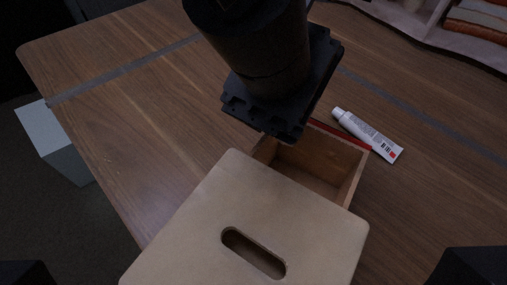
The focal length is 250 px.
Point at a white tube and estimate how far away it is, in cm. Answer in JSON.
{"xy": [380, 145], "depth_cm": 38.3}
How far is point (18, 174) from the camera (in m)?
1.303
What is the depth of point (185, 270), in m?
0.190
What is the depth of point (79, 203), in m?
1.222
